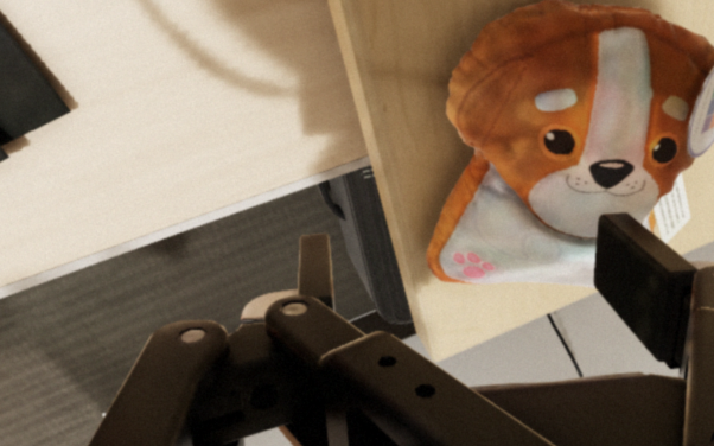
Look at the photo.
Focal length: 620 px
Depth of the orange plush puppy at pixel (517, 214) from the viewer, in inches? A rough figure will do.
9 in
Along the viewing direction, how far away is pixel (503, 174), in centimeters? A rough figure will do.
23 cm
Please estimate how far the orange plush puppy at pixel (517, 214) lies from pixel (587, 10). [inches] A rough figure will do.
3 in
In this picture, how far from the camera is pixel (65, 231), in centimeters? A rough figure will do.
31 cm
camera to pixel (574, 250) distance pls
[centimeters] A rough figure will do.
23 cm
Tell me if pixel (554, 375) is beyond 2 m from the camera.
nope
